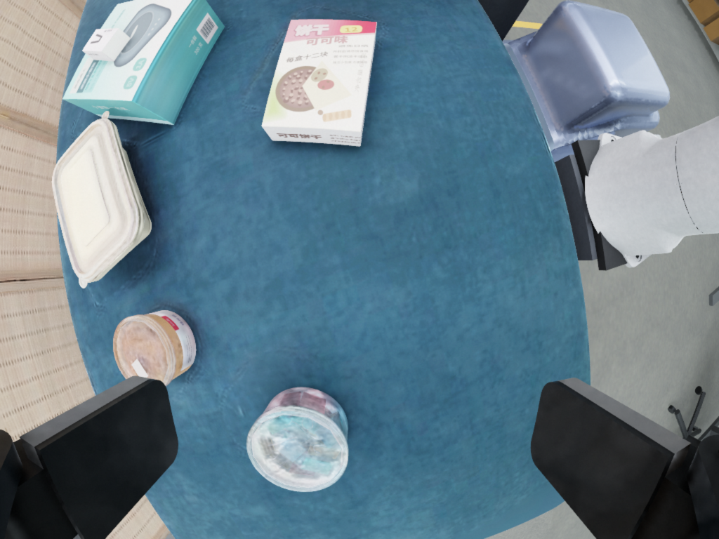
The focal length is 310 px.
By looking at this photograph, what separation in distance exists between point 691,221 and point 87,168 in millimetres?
652

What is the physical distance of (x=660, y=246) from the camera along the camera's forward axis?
240 millimetres

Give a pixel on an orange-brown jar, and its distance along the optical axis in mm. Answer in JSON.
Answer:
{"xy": [180, 331], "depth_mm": 300}

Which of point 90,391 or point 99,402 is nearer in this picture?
point 99,402

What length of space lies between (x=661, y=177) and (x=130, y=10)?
26.14 inches

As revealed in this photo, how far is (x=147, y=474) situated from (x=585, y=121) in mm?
635

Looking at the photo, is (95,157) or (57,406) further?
(57,406)

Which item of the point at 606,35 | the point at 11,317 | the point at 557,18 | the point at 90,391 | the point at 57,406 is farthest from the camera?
the point at 90,391

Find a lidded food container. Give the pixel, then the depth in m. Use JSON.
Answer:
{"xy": [145, 231], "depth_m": 0.304}

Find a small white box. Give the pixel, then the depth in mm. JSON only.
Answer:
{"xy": [111, 40], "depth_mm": 211}

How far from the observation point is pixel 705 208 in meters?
0.151

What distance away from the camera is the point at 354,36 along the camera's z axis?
0.898 ft

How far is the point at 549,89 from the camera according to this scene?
436 mm

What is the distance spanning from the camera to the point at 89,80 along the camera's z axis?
0.772ft

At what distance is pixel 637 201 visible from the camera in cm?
23.6

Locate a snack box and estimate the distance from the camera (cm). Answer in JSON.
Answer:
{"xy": [327, 67], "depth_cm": 27.5}

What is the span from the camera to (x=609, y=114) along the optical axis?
1.173 ft

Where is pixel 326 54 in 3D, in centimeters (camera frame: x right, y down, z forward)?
(-3.5, -22.8, 27.4)

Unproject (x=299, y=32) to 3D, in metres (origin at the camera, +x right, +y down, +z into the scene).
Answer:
(-0.067, -0.265, 0.273)

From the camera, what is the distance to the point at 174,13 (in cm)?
23.4

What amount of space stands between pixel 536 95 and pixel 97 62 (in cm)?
72.4
